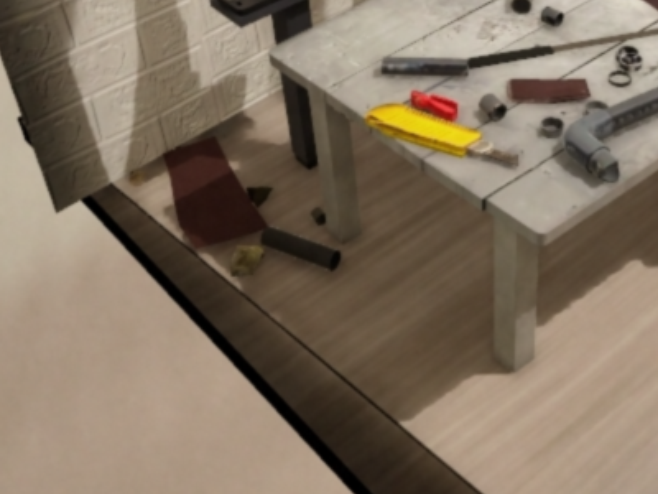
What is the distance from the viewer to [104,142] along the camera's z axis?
175.1 cm

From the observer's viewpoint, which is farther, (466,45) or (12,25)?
(12,25)

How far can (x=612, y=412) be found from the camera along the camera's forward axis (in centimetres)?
136.9

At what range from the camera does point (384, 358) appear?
4.831 ft

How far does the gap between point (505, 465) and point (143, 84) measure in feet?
2.73

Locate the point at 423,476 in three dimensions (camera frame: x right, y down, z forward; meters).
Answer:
(0.114, 0.276, 1.331)

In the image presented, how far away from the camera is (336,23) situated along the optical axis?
4.945 ft

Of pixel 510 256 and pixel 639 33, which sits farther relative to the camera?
pixel 639 33

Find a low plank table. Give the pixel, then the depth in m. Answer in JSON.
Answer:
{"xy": [347, 41], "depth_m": 1.472}

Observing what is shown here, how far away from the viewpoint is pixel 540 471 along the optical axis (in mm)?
1318

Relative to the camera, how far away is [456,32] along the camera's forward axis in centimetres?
146.4

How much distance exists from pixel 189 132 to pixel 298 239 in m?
0.36

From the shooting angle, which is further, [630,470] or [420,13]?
[420,13]

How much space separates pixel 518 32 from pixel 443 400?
0.49 meters

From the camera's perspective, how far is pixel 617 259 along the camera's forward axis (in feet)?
5.12

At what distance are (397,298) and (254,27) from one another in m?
0.57

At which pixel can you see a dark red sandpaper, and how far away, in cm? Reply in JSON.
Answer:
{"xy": [206, 196], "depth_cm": 174.9}

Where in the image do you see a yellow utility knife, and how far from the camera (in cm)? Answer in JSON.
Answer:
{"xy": [436, 134], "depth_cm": 128.7}

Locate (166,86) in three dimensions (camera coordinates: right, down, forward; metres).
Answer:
(-0.259, -0.257, 1.778)

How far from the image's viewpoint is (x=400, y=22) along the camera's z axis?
1.50 meters

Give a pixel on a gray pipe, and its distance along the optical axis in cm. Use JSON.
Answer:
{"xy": [647, 106], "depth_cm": 126.6}
